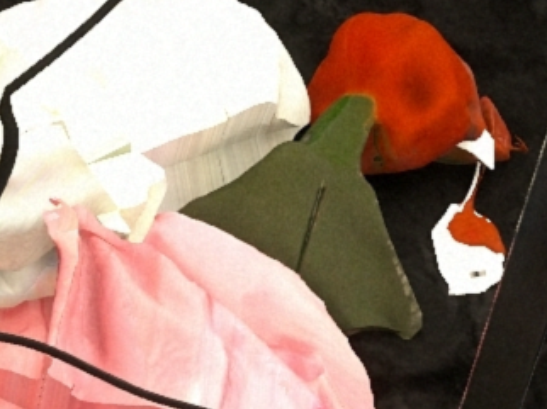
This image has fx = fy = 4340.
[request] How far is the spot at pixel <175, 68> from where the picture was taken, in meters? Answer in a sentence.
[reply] The depth is 2.09 m.
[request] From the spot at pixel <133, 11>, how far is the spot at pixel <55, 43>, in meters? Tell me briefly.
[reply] About 0.05 m.
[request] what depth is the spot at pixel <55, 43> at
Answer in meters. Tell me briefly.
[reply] Estimated at 2.09 m.
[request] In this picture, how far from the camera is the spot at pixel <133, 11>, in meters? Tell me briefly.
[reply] 2.12 m from the camera.
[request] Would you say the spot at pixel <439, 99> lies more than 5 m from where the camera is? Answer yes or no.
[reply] no
